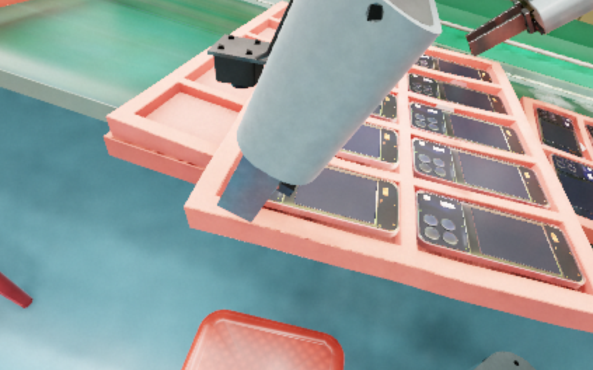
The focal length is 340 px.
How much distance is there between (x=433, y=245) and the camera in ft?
0.989

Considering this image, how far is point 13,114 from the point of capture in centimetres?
165.6

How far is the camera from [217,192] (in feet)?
1.004

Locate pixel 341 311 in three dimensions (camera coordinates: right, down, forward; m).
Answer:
(0.161, 0.450, 1.138)

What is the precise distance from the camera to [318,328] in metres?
1.081

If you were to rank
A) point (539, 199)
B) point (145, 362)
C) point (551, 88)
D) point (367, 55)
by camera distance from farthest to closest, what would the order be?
point (145, 362) > point (551, 88) > point (539, 199) > point (367, 55)

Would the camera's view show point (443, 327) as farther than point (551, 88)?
Yes

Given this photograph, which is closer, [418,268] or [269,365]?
[418,268]

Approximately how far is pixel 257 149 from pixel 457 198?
0.942ft

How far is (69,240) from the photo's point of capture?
1200 millimetres

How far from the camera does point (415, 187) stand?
362 mm

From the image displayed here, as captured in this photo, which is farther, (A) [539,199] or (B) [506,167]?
(B) [506,167]

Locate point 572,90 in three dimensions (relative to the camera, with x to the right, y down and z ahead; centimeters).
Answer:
(70.7, -23.8, 85.5)

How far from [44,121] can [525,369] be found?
2.066 meters

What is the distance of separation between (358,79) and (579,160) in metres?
0.659

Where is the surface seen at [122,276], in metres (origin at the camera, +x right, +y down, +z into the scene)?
(-0.578, 0.312, 1.125)

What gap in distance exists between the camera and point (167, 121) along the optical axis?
0.438m

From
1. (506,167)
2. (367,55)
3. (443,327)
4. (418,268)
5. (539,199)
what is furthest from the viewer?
(443,327)

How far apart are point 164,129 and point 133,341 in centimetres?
84.7

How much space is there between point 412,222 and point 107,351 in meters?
1.010

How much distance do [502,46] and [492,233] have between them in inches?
34.43

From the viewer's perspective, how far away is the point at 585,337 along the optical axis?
47.24 inches

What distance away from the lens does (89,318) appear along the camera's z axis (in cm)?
100.8
